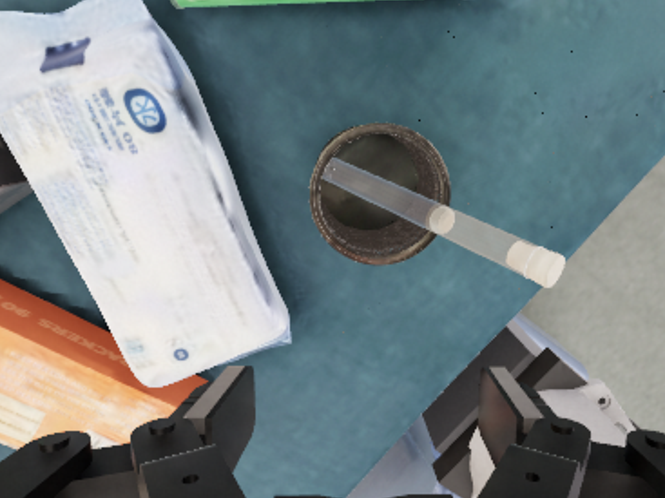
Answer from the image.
Question: Estimate the camera's range to pixel (131, 46).
Answer: 29.2 cm

Question: Estimate the camera's range to pixel (163, 267).
Answer: 31.4 cm

Question: Estimate the camera's range to the clear test tube seen at (365, 187).
Answer: 33.2 cm

Question: Estimate the camera's range to pixel (504, 332).
Answer: 49.2 cm

Question: Estimate the camera's range to pixel (508, 26).
Answer: 35.7 cm

Question: Estimate the camera's range to pixel (408, 107).
Answer: 37.2 cm

